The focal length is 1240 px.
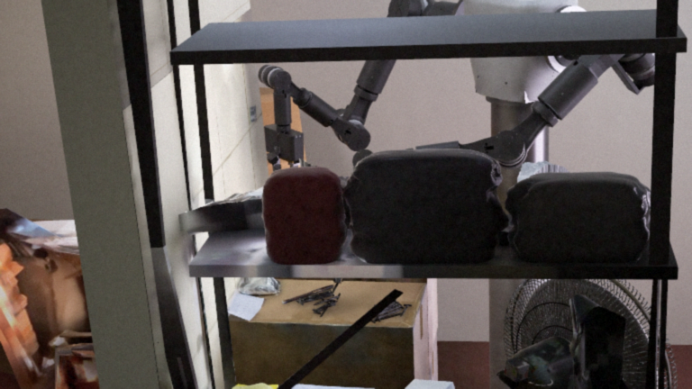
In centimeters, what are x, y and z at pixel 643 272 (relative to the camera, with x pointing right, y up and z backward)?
(53.1, -13.9, -221.8)

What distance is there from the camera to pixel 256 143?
10.685 ft

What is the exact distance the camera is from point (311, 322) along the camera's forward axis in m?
2.817

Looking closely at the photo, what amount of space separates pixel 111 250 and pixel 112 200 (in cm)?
9.9

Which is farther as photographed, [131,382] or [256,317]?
[256,317]

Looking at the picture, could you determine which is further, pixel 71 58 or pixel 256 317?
pixel 256 317

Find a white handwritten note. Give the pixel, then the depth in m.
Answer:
(244, 310), 2.902 m

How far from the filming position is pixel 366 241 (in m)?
2.300

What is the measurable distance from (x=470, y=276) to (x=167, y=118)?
0.690 meters

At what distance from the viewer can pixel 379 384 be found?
282.4 centimetres

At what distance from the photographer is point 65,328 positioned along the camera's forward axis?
14.318 ft

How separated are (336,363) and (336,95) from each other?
6.167ft

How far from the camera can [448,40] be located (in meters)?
2.176

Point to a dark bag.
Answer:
[602, 225]

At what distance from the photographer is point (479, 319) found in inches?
186.90

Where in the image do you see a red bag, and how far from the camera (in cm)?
(293, 202), 228.1 cm

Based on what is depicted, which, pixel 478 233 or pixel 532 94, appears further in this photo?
pixel 532 94

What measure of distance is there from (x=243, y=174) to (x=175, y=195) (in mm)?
597

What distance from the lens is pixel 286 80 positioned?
344.2cm

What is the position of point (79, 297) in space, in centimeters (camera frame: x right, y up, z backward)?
(-93.0, -36.0, -434.6)
